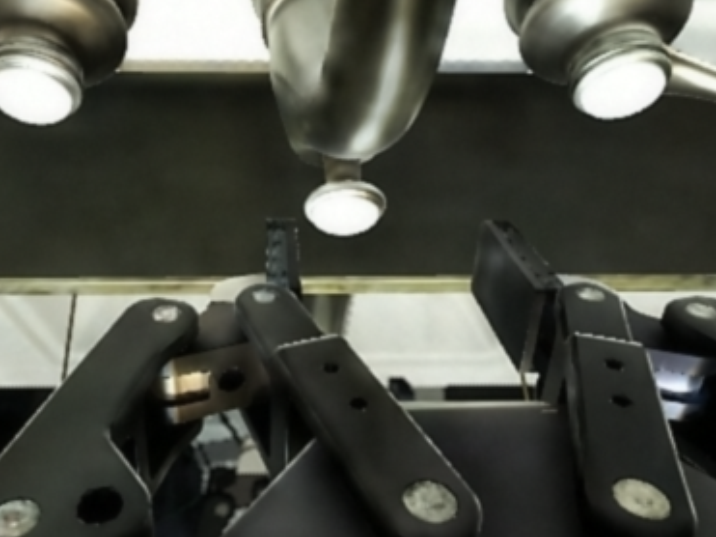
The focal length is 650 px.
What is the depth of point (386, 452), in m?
0.082
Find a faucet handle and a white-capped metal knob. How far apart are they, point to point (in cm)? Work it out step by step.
Faucet handle: pixel (20, 66), depth ≈ 21.5 cm
White-capped metal knob: pixel (344, 196), depth ≈ 21.1 cm
Gap across the image ≈ 11.5 cm
Depth gap = 21.5 - 21.1 = 0.4 cm
Total distance = √(gap across the image² + depth gap²) = √(11.5² + 0.4²) = 11.5 cm
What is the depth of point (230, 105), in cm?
28.9
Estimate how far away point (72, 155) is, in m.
0.275
